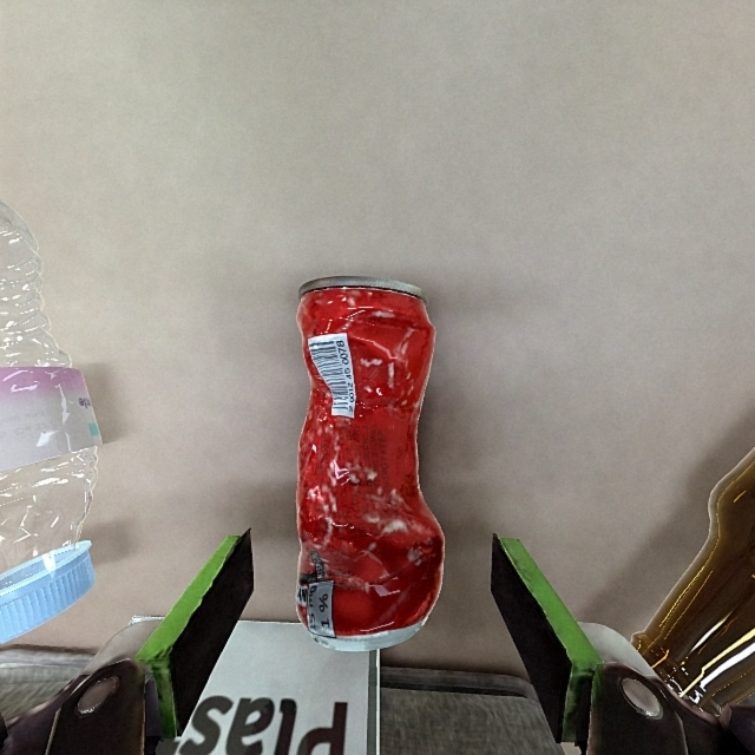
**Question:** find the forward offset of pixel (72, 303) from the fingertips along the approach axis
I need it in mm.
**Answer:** Pixel (72, 303): 38 mm.

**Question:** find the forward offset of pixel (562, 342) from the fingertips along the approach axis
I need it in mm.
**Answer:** Pixel (562, 342): 37 mm.

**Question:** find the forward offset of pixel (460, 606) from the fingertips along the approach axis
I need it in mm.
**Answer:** Pixel (460, 606): 19 mm.

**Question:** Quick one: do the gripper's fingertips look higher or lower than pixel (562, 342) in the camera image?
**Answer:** In the camera image, the gripper's fingertips appear lower than pixel (562, 342).

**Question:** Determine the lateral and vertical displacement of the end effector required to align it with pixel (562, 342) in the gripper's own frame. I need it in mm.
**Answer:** It needs 94 mm to the right and 77 mm up.

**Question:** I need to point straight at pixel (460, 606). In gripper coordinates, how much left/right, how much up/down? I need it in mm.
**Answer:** To center pixel (460, 606) on the tool axis, the gripper moves 44 mm to the right and 55 mm down.

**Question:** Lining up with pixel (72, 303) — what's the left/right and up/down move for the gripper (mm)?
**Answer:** Move 148 mm to the left and 95 mm up to align with pixel (72, 303).

